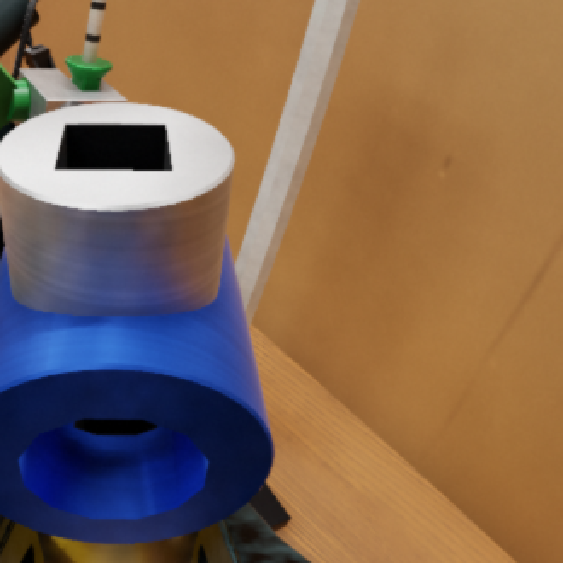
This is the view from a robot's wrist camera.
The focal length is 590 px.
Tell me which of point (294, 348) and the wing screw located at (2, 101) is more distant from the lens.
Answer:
Point (294, 348)
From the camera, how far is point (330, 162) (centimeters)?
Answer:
51.8 cm
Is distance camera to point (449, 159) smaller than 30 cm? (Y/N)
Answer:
N
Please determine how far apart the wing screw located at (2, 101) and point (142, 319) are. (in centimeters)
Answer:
20.9 cm
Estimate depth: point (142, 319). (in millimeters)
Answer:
50 mm
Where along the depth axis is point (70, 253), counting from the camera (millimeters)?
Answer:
45 mm
